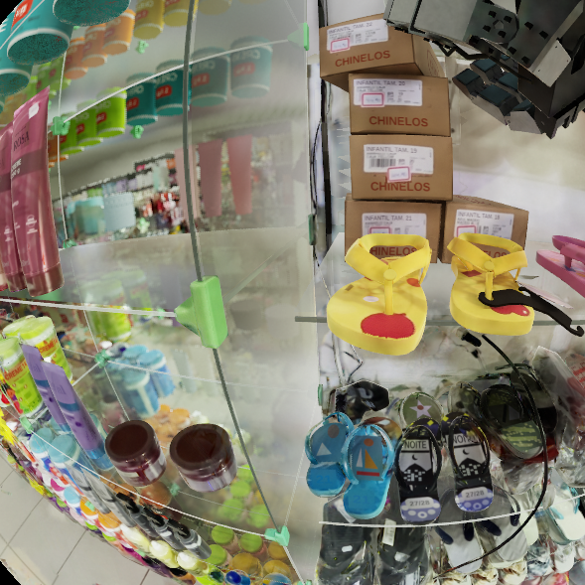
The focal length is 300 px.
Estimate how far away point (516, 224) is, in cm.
26.0
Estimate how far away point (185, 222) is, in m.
0.451
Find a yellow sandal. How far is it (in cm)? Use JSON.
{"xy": [364, 320], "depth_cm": 15.1}
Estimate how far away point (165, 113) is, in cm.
38.2
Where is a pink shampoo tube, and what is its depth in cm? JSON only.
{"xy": [36, 251], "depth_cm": 17.3}
